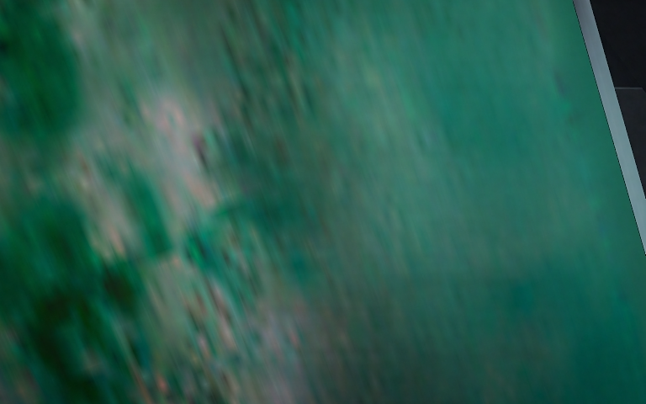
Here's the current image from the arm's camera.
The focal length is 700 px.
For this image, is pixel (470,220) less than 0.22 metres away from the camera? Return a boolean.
True
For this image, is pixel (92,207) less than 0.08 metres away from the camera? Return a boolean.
False
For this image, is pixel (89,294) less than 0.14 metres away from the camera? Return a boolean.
True
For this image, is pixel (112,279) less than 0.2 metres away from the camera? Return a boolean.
True
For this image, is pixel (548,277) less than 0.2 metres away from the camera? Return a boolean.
True
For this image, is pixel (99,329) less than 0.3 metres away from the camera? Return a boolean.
True
